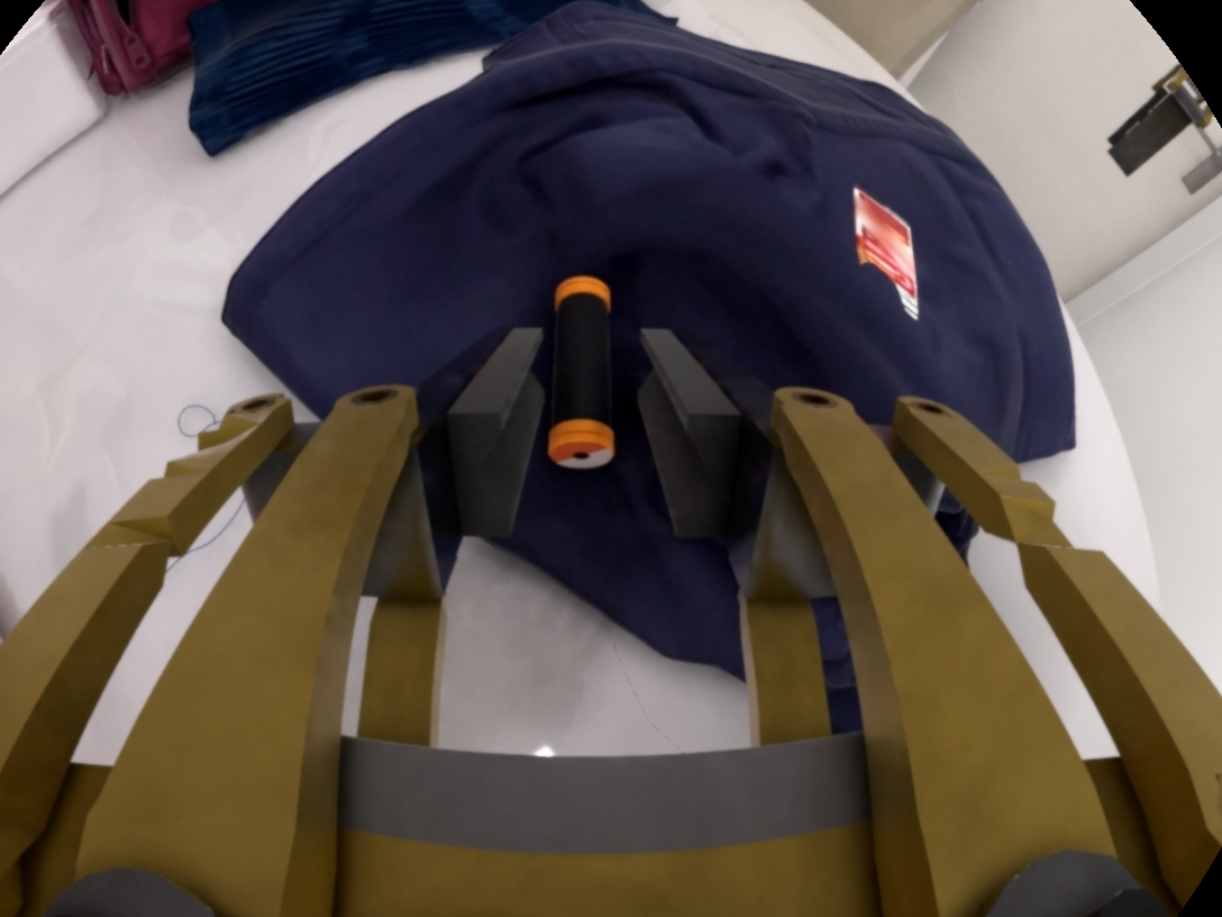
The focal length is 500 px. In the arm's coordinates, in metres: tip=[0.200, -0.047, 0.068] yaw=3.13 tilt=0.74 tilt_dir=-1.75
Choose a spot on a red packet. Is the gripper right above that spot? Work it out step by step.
Red packet: at (877, 226)
Spot straight below the gripper: (587, 375)
Offset right in the picture ≈ 0.106 m
Offset up in the picture ≈ 0.068 m
Picture right, in the arm's axes = (cos(yaw), sin(yaw)) = (cos(3.13), sin(3.13)) = (-1.000, 0.012)
Picture up, in the arm's axes = (-sin(yaw), cos(yaw)) = (-0.012, -1.000)
Move = offset right * picture right + offset up * picture up = 0.106 * (-1.000, 0.012) + 0.068 * (-0.012, -1.000) = (-0.107, -0.067) m
Goal = tip + move = (0.200, -0.047) + (-0.107, -0.067) = (0.093, -0.114) m
Distance to move = sqrt((-0.107)^2 + (-0.067)^2) = 0.126 m
Lined up (within 0.02 m)? 0.126 >= 0.02, so no
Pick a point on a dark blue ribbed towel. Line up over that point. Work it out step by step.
Dark blue ribbed towel: at (318, 9)
Spot straight below the gripper: (587, 375)
Offset right in the picture ≈ -0.164 m
Offset up in the picture ≈ 0.253 m
Picture right, in the arm's axes = (cos(yaw), sin(yaw)) = (cos(3.13), sin(3.13)) = (-1.000, 0.012)
Picture up, in the arm's axes = (-sin(yaw), cos(yaw)) = (-0.012, -1.000)
Move = offset right * picture right + offset up * picture up = -0.164 * (-1.000, 0.012) + 0.253 * (-0.012, -1.000) = (0.161, -0.255) m
Goal = tip + move = (0.200, -0.047) + (0.161, -0.255) = (0.361, -0.302) m
Distance to move = sqrt(0.161^2 + (-0.255)^2) = 0.302 m
Lined up already (within 0.02 m)? 0.302 >= 0.02, so no
